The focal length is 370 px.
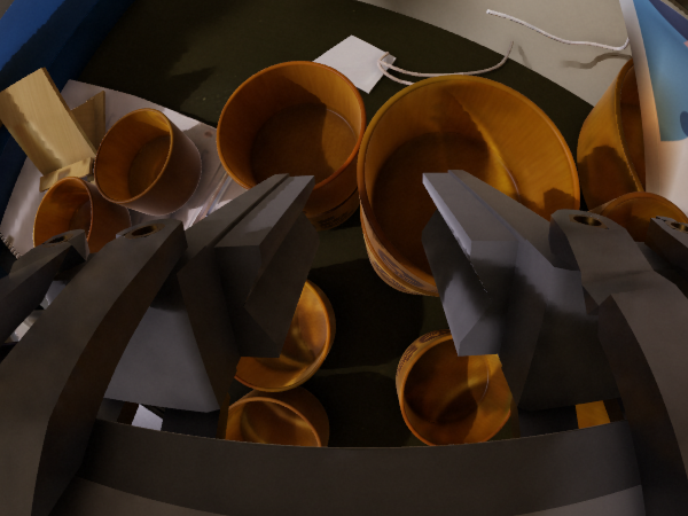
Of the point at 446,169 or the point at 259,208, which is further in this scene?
the point at 446,169

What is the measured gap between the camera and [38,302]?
1.39 inches

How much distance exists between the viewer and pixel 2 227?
12.90 inches

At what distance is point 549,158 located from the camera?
13.4 centimetres

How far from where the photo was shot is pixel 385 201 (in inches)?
6.80

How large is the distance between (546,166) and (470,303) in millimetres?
113

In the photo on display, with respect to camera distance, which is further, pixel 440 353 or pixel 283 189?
pixel 440 353

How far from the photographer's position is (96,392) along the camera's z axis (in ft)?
0.068

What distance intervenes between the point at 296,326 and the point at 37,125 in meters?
0.324

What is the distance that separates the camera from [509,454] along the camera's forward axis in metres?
0.017

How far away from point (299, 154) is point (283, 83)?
0.050m

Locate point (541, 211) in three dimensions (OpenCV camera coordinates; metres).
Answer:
(0.089, -0.022, 0.147)

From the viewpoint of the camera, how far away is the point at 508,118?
0.142 metres

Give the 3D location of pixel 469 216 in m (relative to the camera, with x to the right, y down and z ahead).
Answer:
(0.022, -0.008, 0.062)

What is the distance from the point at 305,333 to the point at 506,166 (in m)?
0.191

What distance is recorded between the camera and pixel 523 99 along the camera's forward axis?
12.5cm

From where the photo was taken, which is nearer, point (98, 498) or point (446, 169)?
point (98, 498)
